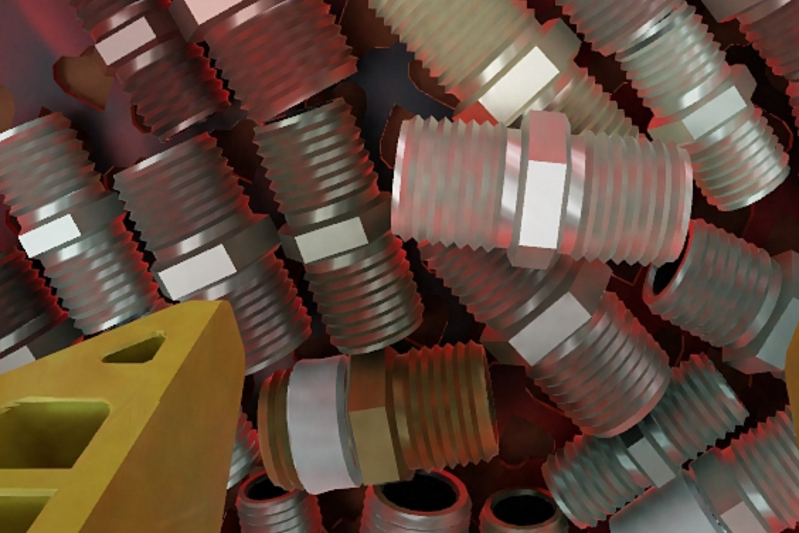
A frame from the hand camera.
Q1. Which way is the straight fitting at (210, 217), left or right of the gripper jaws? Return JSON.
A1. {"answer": "left"}

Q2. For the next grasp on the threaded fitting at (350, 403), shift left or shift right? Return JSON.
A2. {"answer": "left"}

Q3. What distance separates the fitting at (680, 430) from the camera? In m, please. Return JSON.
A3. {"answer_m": 0.159}

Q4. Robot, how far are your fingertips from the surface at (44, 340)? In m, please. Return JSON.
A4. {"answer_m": 0.094}

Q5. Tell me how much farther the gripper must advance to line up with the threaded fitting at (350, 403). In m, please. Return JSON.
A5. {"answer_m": 0.016}

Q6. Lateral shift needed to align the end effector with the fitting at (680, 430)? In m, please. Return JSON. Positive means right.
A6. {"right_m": 0.032}

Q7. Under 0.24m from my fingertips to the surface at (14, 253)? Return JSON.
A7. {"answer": true}

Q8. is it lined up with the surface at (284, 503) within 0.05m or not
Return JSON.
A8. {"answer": false}

